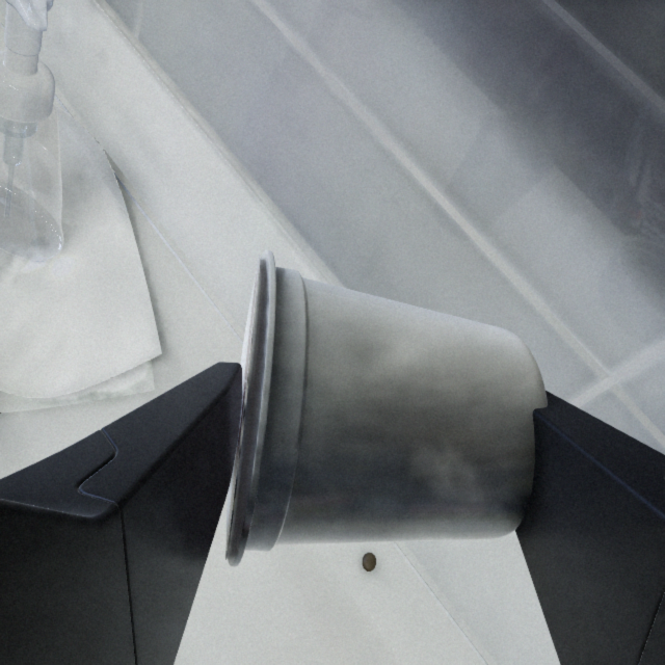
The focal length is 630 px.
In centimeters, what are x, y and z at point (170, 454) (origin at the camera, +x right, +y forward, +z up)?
(-1.9, 7.3, -1.4)

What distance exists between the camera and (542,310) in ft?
1.08

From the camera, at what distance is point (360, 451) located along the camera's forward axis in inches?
3.36

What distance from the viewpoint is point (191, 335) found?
1.569 ft

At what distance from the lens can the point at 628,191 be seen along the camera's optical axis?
0.924ft

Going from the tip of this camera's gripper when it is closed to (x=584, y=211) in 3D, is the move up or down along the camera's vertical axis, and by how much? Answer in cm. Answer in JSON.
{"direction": "up", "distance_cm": 6.9}

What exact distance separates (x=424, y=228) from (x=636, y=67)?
13.4 cm

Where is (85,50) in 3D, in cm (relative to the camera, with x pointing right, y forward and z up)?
(-20.1, 51.6, 23.0)

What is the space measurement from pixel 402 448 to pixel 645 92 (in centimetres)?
24.3

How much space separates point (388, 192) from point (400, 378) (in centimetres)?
29.7

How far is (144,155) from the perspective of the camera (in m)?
0.51

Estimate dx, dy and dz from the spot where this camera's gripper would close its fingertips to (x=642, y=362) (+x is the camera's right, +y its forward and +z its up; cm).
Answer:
(14.4, 19.1, -0.3)

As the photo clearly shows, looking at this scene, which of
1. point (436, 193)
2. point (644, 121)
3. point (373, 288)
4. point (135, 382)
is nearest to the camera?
point (644, 121)

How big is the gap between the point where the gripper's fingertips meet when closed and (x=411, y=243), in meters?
0.27

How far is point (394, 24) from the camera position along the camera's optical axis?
1.085 ft

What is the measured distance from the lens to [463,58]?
1.022ft

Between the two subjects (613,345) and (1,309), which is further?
(1,309)

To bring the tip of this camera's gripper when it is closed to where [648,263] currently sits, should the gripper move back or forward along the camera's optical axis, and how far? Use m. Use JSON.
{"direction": "forward", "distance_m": 0.173}

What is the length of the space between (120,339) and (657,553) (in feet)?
1.36

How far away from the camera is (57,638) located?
2.01 inches

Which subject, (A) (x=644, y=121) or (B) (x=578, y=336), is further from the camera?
(B) (x=578, y=336)

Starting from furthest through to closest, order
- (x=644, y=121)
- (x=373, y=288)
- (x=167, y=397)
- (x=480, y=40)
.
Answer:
(x=373, y=288) → (x=480, y=40) → (x=644, y=121) → (x=167, y=397)

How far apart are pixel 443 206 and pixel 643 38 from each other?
12.3 centimetres

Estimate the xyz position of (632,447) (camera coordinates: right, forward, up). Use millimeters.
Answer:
(39, 82, -15)

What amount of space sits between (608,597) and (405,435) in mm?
31

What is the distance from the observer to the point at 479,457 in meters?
0.09

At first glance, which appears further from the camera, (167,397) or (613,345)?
(613,345)
